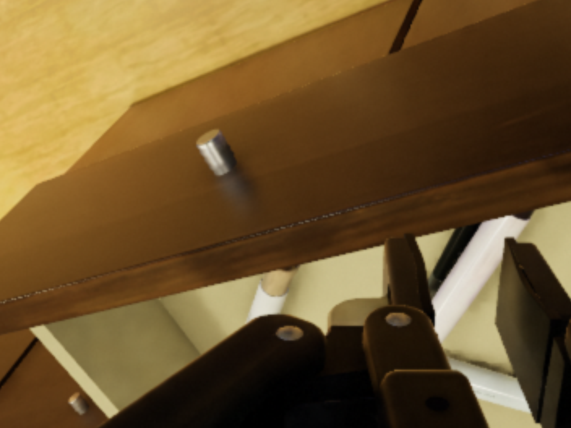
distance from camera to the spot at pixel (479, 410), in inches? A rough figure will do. About 4 in from the camera.
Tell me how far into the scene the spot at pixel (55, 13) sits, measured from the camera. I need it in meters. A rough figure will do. Depth: 1.55 m.
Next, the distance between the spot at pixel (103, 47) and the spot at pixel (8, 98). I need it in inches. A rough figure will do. Close to 13 in.
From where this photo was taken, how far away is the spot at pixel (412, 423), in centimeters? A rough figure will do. About 9 cm from the camera.
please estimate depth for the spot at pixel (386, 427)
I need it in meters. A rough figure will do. Maybe 0.10 m.
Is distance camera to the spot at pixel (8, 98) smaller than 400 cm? Yes
